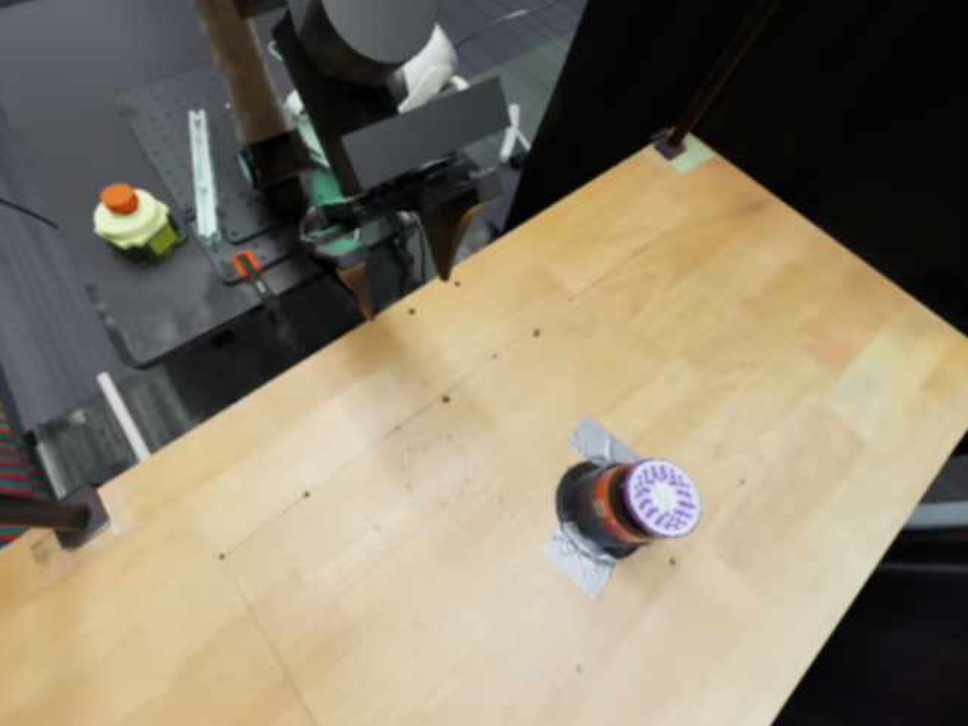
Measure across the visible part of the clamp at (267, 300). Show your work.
Actual span ≈ 16.5 cm
Edges: (238, 252), (296, 348)
Span in pixels = √((296 − 238)² + (348 − 252)²) = 112 px
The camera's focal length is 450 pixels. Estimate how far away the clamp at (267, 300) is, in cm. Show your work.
Depth = focal length × actual span ÷ span in pixels = 450 × 16.5 ÷ 112 = 66.3 cm
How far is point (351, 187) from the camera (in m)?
0.221
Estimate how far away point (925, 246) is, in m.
0.672
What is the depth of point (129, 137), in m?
0.752
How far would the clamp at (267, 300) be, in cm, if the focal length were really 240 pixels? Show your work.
Depth = focal length × actual span ÷ span in pixels = 240 × 16.5 ÷ 112 = 35.4 cm
